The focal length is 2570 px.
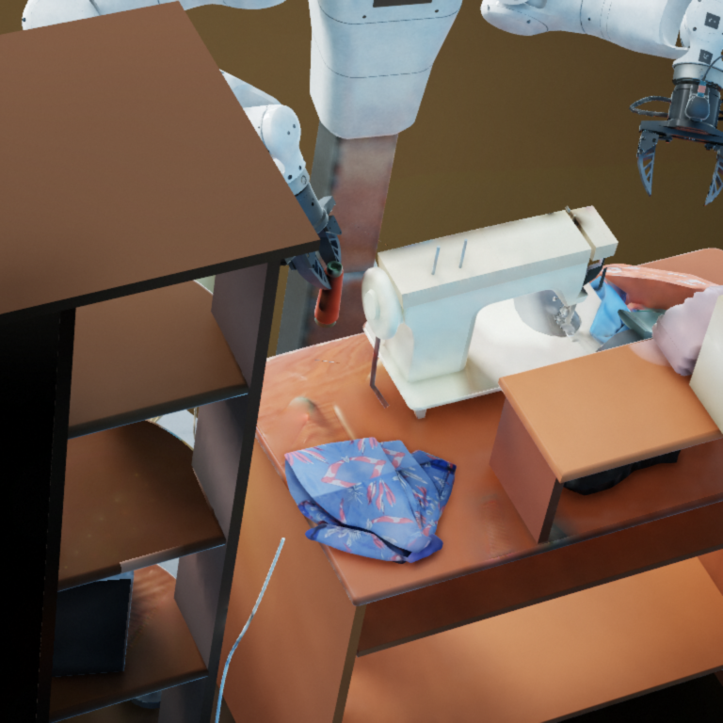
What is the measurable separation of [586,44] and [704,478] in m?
1.95

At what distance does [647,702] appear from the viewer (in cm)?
436.4

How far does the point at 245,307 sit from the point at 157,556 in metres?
0.41

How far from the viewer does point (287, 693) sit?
394.7 cm

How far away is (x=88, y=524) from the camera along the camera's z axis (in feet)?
10.77

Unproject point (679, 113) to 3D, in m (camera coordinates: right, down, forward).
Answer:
(0.469, -0.366, 3.788)

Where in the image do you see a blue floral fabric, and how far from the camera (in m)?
[369,475], 3.681 m

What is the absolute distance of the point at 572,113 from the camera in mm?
5368

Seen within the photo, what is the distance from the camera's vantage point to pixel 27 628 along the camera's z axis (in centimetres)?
310.7

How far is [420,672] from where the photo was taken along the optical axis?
4.14m

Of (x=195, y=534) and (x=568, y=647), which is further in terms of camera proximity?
(x=568, y=647)

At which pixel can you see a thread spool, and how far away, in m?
(329, 317), 3.755 m

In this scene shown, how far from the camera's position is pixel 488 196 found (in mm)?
5164

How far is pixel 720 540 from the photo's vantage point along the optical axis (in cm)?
393.2

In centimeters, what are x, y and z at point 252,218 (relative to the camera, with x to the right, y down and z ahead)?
(-11.9, -15.6, 281.2)

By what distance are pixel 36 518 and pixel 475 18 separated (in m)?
2.81

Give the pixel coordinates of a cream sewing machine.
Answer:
(473, 317)

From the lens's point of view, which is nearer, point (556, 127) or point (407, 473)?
point (407, 473)

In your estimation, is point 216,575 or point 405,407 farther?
point 405,407

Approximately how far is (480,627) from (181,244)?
160.1cm
